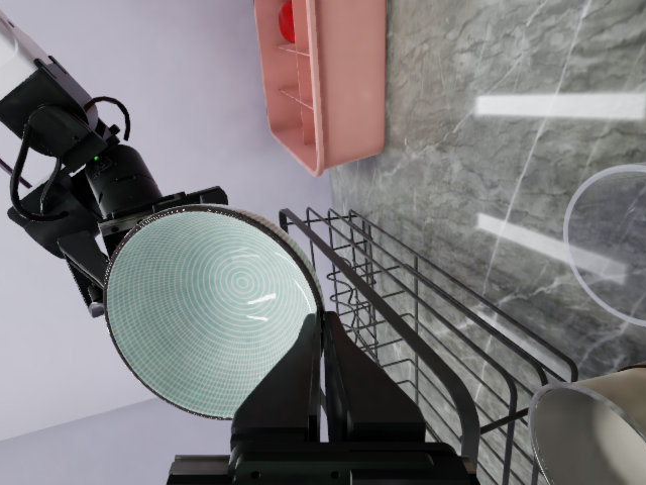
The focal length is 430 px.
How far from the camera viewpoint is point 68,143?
35.3cm

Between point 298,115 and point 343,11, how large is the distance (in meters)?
0.259

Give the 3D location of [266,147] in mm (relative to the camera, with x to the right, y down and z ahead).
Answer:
(-95, -160, 724)

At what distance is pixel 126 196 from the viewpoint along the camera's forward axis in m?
0.375

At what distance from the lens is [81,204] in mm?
394

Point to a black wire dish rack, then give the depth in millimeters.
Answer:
(459, 400), 229 millimeters

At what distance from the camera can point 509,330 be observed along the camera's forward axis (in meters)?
0.361

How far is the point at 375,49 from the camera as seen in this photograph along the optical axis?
44.2 cm

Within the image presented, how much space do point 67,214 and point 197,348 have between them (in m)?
0.232

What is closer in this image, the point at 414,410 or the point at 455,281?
the point at 414,410

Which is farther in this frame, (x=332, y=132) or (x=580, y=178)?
(x=332, y=132)

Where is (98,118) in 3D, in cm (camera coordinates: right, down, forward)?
(-22.4, -12.3, 42.1)

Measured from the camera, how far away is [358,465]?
109mm

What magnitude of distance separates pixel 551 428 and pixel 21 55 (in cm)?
44.3

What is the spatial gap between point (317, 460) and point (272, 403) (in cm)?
2.6

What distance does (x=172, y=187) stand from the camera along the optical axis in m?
0.686

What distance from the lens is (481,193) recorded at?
1.171 feet

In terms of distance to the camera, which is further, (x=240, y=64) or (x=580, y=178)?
(x=240, y=64)
